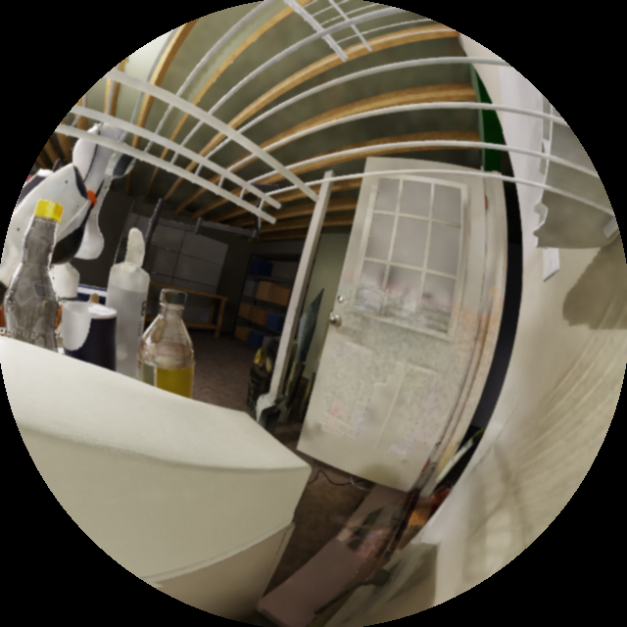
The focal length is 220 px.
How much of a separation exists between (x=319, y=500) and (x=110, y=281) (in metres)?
1.449

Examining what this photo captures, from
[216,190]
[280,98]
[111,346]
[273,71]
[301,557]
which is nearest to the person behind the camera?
[216,190]

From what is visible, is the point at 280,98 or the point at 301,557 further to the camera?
the point at 280,98

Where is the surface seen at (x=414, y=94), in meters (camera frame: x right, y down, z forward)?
(0.582, -1.256, 0.698)

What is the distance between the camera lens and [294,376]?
185.5 cm

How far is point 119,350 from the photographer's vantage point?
0.266 metres

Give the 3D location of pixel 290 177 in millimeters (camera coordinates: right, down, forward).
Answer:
(-18, -108, 151)

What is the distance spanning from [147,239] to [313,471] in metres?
1.758

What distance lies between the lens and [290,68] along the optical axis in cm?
73.5

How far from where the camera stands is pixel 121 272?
10.09 inches

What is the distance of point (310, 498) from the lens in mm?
994

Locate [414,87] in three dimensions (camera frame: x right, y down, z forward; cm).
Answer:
(60.7, -135.1, 69.4)

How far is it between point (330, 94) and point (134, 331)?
5.592 feet

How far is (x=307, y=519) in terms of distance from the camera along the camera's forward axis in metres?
0.812

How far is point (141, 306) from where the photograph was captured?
29.9cm

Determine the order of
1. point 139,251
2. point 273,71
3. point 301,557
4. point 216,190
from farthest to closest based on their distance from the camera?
point 273,71 → point 301,557 → point 139,251 → point 216,190

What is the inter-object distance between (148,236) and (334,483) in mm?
1844

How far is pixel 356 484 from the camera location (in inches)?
46.45

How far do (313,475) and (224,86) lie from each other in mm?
2881

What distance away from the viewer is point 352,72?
2.338 feet

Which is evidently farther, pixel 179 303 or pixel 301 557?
pixel 301 557

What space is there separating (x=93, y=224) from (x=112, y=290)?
0.509 meters

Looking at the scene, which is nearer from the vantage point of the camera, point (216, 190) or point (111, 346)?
point (216, 190)
